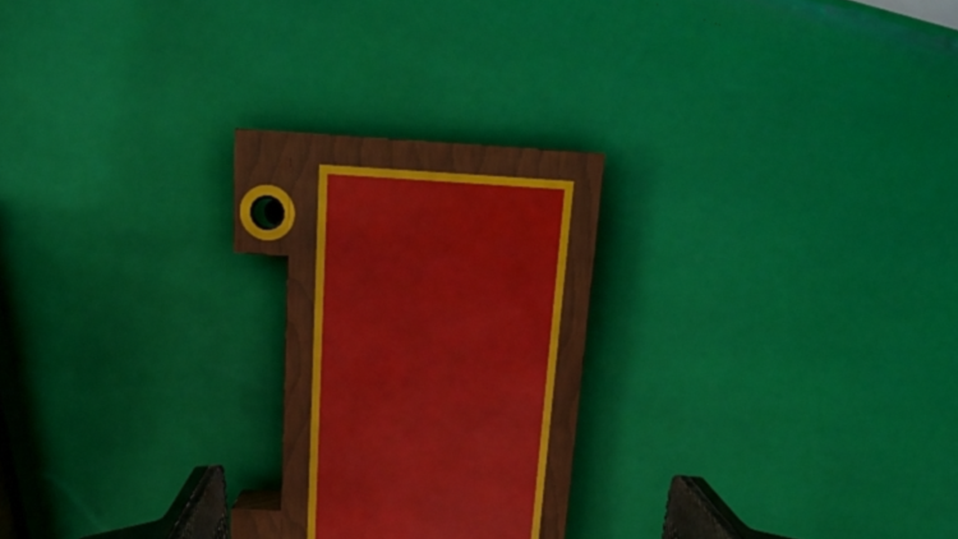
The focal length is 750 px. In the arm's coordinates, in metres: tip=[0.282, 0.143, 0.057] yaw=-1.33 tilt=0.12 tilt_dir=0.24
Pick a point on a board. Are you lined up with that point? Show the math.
Board: at (475, 364)
Spot straight below the gripper: (440, 439)
Error right in the image ~ 0.009 m
Error up in the image ~ 0.020 m
Image right, in the arm's axes = (cos(yaw), sin(yaw)) = (cos(-1.33), sin(-1.33)) = (0.238, -0.971)
Image up, in the arm's axes = (-sin(yaw), cos(yaw)) = (0.971, 0.238)
Move = error right * image right + error up * image up = 0.009 * (0.238, -0.971) + 0.020 * (0.971, 0.238) = (0.022, -0.004) m
New position = tip + move = (0.282, 0.143) + (0.022, -0.004) = (0.304, 0.139) m
Length of the move = sqrt(0.022**2 + (-0.004)**2) = 0.022 m
Lined up (within 0.02 m)? 0.022 >= 0.02, so no
